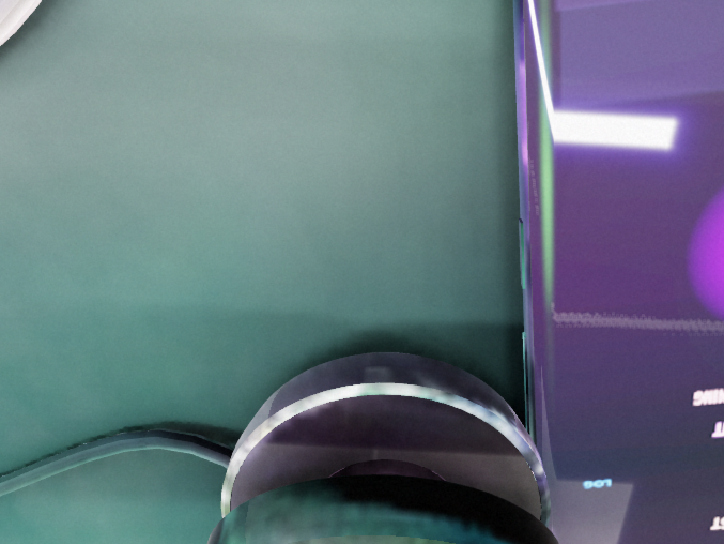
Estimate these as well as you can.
how far is it the black round charging dock at column 427, row 470 to the point at column 411, row 84
around 61 mm
How far away from the viewer does the black round charging dock at column 427, row 470 sit?
around 110 mm
What is the distance between the camera and the point at column 16, row 120?
around 103 mm
If I drew a straight line from the point at column 153, row 371 to the point at column 217, row 267, how long would it be?
around 25 mm
Give the depth of the point at column 25, row 175 relative to the camera.
around 106 mm
Check: the point at column 86, row 79 nearer than 200 mm to camera? True or false?
true
Give me the difference in range between the point at column 153, row 371 and the point at column 411, row 84, the first being farther.
around 24 mm
